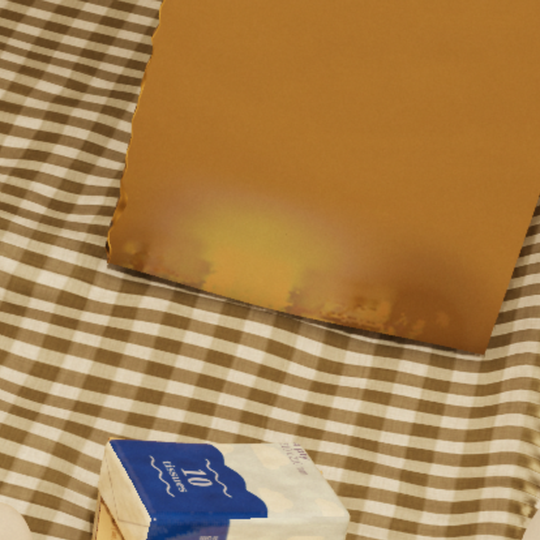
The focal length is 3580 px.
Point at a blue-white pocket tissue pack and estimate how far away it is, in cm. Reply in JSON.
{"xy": [238, 489], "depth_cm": 118.6}
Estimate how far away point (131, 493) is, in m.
1.174
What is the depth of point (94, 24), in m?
1.615
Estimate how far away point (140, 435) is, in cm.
131.4
